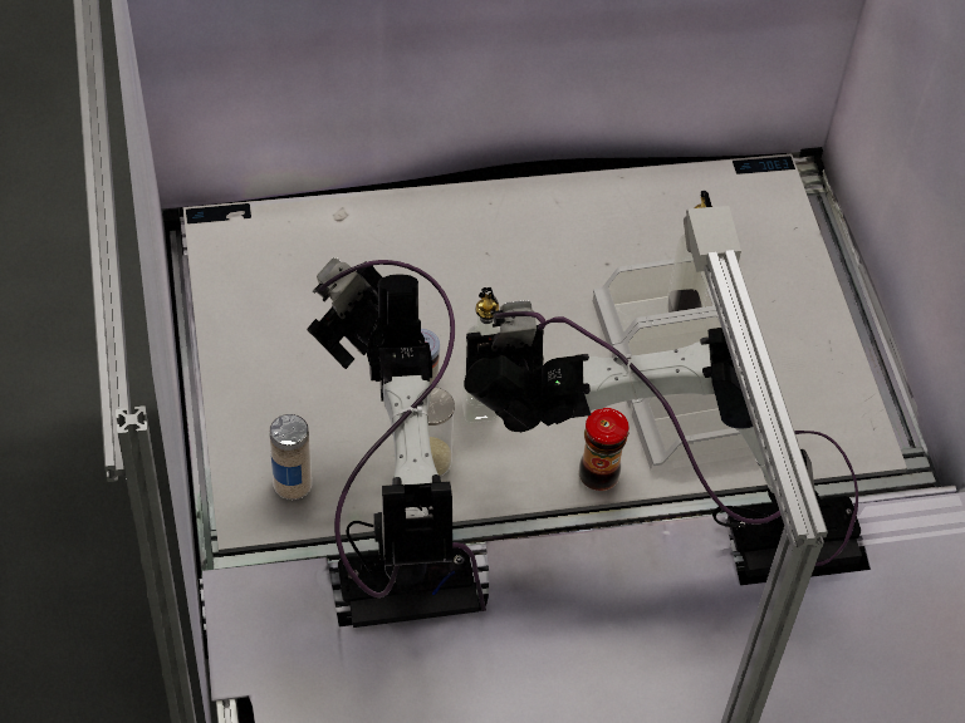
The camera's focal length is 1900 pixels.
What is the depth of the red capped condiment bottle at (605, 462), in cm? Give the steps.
True size ≈ 6.5 cm
Endpoints: (580, 458), (621, 465)
Size in the image = √((621 − 580)² + (465 − 458)²) = 42 px
Depth = focal length × true size / size in the image = 1900 × 6.5 / 42 = 294.0 cm
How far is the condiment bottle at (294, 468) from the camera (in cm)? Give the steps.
True size ≈ 5.9 cm
Endpoints: (272, 470), (311, 468)
Size in the image = √((311 − 272)² + (470 − 468)²) = 39 px
Depth = focal length × true size / size in the image = 1900 × 5.9 / 39 = 287.4 cm
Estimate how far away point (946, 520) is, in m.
3.003
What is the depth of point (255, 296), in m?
3.217
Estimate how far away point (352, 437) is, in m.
3.052
